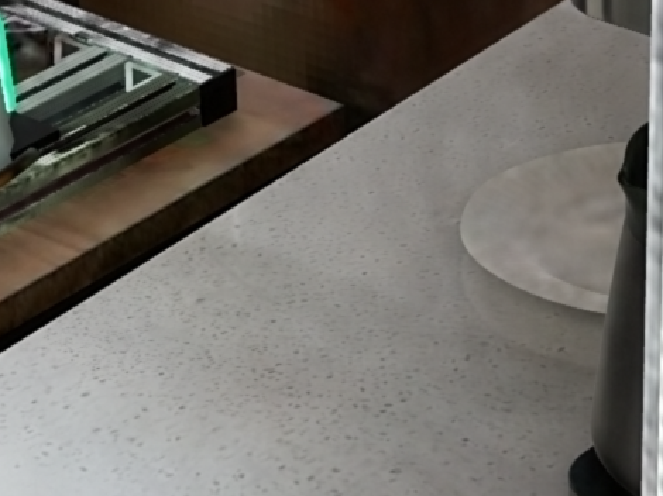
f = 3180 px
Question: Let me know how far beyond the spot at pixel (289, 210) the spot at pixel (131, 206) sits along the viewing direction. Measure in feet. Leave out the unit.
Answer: 1.1

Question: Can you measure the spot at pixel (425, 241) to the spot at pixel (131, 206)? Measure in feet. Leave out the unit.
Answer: 1.4

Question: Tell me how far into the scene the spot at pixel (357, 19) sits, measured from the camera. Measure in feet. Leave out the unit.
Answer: 9.7

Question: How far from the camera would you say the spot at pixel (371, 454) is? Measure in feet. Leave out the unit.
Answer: 5.6

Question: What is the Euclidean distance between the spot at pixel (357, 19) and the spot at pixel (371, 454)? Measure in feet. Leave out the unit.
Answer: 4.2

